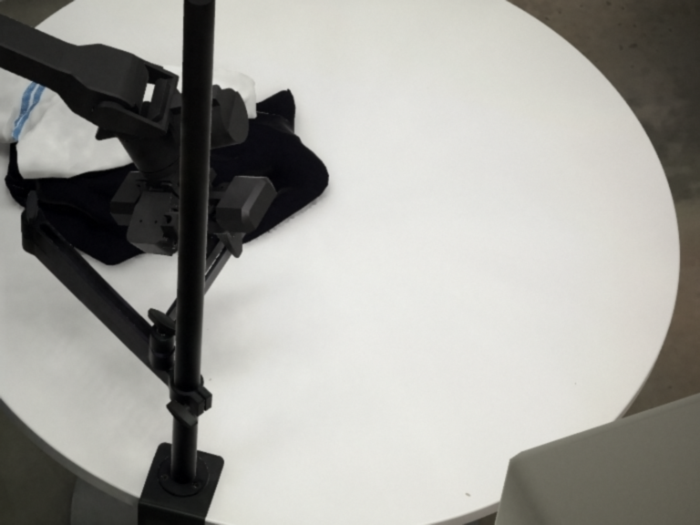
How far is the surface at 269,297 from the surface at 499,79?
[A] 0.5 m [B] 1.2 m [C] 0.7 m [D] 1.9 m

A

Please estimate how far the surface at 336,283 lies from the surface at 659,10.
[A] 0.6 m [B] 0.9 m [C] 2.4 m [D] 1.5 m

D

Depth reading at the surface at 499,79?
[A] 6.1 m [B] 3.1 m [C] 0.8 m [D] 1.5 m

B

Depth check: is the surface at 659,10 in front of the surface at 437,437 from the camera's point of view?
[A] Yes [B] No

B

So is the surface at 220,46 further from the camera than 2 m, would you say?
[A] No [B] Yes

B

